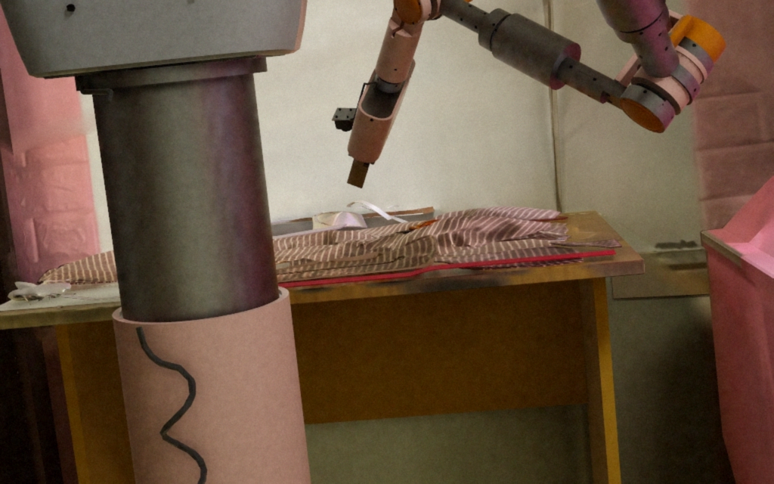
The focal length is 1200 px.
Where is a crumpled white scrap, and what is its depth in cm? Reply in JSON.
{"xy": [20, 295], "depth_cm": 155.0}
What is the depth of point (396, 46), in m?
1.50
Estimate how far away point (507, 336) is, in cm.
188.2
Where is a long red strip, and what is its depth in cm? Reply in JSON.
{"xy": [535, 258], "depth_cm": 147.9}
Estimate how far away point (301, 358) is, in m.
1.91
